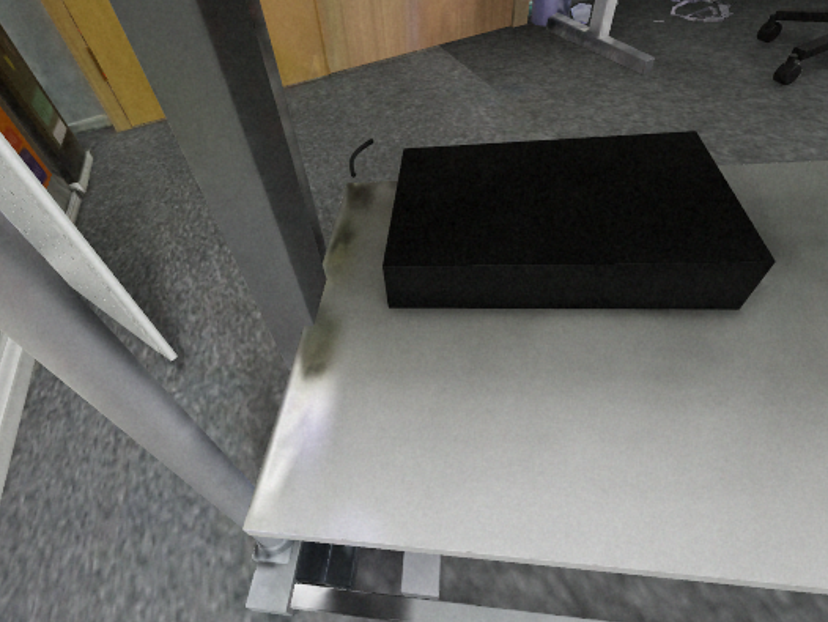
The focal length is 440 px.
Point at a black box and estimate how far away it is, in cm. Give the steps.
Position in the image: (531, 227)
Edges: (390, 220), (750, 220)
Apparent span = 750 − 390 = 360 px
Actual span ≈ 36.4 cm
Distance = focal length × actual span ÷ apparent span = 440 × 36.4 ÷ 360 = 44.5 cm
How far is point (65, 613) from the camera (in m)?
0.678
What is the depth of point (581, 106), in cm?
142.3
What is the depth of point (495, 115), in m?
1.458
